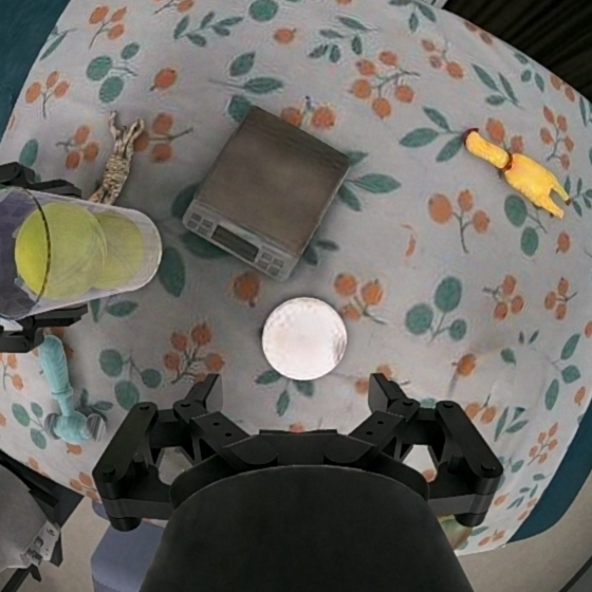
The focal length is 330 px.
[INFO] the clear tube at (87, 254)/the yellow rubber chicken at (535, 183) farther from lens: yellow rubber chicken
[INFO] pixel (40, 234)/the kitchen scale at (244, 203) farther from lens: kitchen scale at (244, 203)
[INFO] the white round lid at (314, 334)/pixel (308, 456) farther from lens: white round lid at (314, 334)
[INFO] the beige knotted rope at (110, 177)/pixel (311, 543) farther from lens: beige knotted rope at (110, 177)
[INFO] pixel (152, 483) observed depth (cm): 9.3
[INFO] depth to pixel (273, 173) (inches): 10.3
